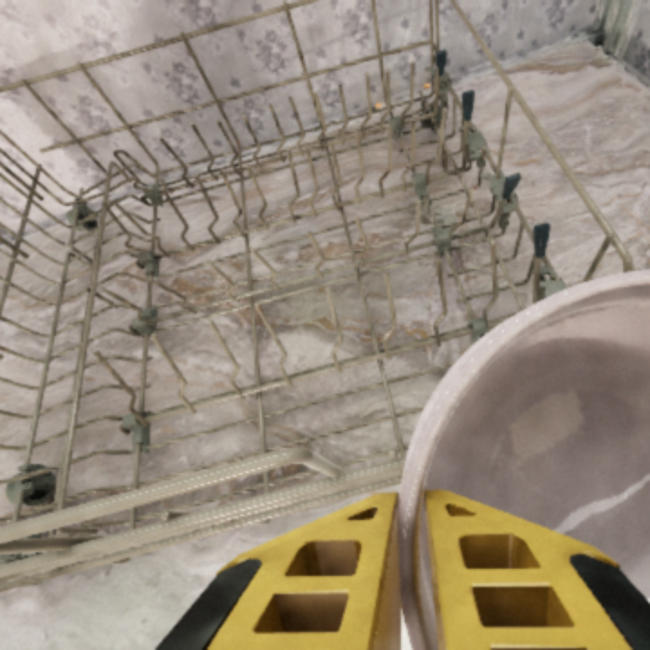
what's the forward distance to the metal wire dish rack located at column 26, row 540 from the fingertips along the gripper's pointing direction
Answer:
roughly 43 millimeters
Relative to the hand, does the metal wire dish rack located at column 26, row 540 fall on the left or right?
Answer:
left
